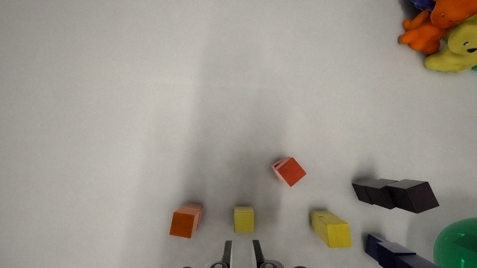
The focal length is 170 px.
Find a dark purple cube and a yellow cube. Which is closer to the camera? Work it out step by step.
Dark purple cube: pixel (408, 200), depth ≈ 17.5 cm
Yellow cube: pixel (241, 223), depth ≈ 22.0 cm
Depths: 17.5 < 22.0
Closer: dark purple cube
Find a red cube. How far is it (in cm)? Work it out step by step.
Pixel: (293, 174)
Opposite edges: (281, 161), (297, 181)
Span in the image = √((297 - 281)² + (181 - 161)²) = 26 px
Actual span ≈ 3.0 cm
Depth = focal length · actual span / span in the image = 170 · 3.0 / 26 = 19.6 cm
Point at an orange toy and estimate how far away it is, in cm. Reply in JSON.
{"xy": [451, 12], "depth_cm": 22.6}
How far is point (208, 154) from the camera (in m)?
0.260
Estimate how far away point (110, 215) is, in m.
0.249
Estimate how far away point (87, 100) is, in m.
0.277
